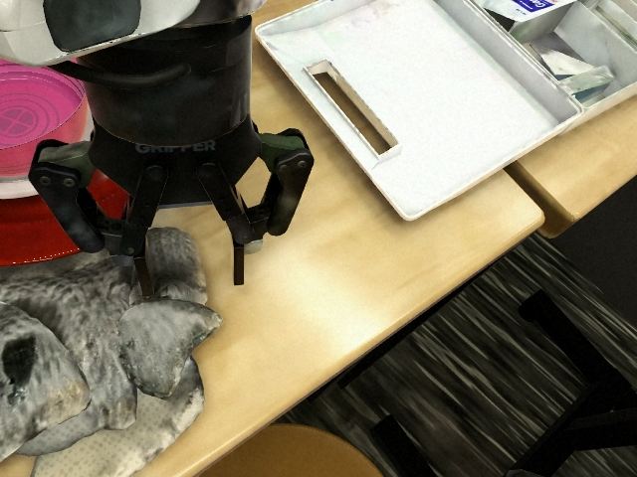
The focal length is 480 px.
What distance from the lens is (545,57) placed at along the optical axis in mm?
469

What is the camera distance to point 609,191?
45.2 centimetres

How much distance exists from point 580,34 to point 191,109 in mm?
474

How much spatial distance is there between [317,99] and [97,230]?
22.8cm

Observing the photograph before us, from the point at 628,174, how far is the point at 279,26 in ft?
1.19

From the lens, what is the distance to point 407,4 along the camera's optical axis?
0.50m

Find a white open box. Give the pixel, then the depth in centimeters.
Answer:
(398, 68), 46.6 centimeters

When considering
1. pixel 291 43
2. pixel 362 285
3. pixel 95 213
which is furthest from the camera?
pixel 291 43

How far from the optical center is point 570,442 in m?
1.18

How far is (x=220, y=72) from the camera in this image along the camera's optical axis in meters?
0.20

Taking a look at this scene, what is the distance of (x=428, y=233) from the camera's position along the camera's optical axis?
1.286 feet

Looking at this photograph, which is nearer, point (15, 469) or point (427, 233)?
point (15, 469)

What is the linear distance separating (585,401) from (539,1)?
43.53 inches

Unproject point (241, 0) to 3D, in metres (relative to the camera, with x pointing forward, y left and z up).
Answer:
(0.177, 0.028, 0.088)

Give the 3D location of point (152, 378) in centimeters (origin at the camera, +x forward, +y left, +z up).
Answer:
(29.7, 10.2, -8.6)

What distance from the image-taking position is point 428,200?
0.40 metres

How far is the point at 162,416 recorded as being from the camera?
290 mm

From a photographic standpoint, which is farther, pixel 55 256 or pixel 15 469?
pixel 55 256
